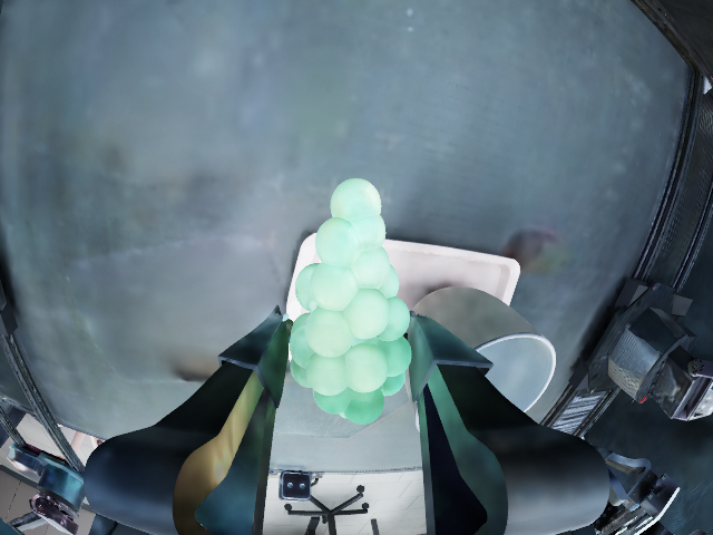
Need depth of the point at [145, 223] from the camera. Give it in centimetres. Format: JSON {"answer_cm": 23.8}
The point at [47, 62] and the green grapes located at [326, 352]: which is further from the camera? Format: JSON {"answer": "point at [47, 62]"}
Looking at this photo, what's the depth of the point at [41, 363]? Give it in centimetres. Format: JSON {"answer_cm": 28.3}
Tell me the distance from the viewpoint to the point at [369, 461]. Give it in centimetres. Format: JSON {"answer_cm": 43.9}
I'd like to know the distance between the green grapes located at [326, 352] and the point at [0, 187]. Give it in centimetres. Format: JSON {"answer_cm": 38.6}
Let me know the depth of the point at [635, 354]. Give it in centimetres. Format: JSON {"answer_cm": 32.2}
